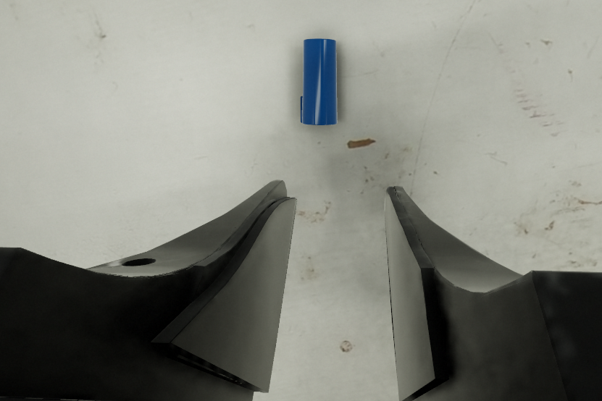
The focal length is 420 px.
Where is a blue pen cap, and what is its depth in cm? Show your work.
Location: (322, 74)
Edges: (317, 38), (318, 125)
Span in the image = sqrt((318 - 317)**2 + (125 - 38)**2) = 87 px
True span ~ 3.5 cm
Distance = focal length * true span / span in the image = 420 * 3.5 / 87 = 16.9 cm
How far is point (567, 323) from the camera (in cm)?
3.2
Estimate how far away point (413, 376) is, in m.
0.091
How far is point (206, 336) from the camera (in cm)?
7.0
